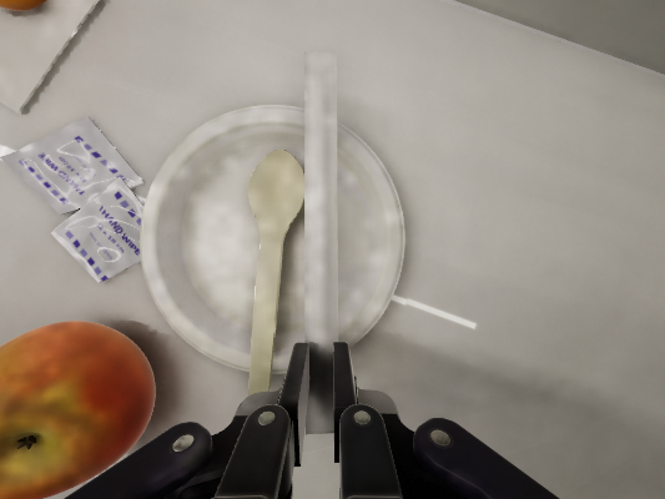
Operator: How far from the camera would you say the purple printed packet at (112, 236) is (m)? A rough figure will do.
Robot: 0.16 m
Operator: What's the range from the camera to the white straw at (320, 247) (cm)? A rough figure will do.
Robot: 11 cm
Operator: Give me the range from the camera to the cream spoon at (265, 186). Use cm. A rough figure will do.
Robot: 16 cm
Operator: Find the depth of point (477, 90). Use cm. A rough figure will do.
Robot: 16 cm
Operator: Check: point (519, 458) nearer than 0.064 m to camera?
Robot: No
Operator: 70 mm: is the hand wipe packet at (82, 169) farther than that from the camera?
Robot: Yes
